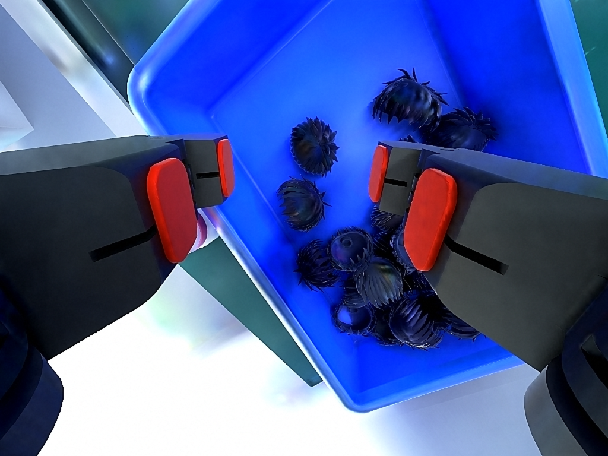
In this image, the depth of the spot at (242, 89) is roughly 24.7 cm.
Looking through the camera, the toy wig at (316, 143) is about 21.6 cm away.
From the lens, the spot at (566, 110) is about 14.8 cm away.
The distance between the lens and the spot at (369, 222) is 27.8 cm.
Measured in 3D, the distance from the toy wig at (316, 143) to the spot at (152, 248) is 18.5 cm.
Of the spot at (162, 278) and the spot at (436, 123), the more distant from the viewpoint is the spot at (436, 123).
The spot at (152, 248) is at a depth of 6.4 cm.
